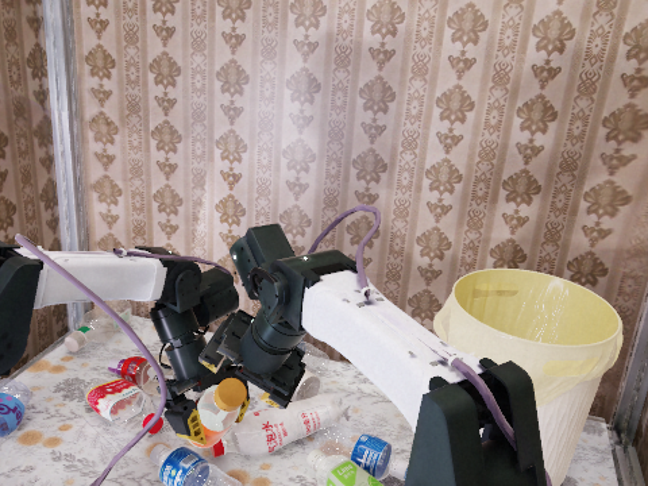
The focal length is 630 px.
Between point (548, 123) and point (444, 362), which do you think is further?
point (548, 123)

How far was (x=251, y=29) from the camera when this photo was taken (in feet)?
3.849

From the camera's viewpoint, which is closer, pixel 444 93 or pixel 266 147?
pixel 444 93

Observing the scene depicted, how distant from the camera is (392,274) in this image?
127.2 centimetres

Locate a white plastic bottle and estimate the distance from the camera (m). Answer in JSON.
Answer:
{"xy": [304, 420], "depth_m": 1.094}

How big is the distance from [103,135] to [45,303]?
72.2cm

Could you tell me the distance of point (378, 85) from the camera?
1.149m

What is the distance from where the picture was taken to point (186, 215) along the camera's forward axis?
1351 mm

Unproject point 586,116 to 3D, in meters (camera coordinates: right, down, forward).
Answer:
(0.448, -0.215, 1.073)

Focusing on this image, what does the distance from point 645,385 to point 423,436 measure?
91.1cm

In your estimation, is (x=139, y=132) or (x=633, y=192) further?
(x=139, y=132)

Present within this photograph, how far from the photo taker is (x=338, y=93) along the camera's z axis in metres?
1.174

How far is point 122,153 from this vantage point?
1.339 m

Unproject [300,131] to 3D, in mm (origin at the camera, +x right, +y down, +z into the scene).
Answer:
(-45, -214, 1219)

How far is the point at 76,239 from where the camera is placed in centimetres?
139.9

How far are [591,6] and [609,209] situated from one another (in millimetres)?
349

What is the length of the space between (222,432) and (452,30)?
75.4 centimetres

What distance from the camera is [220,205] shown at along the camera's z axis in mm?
1324
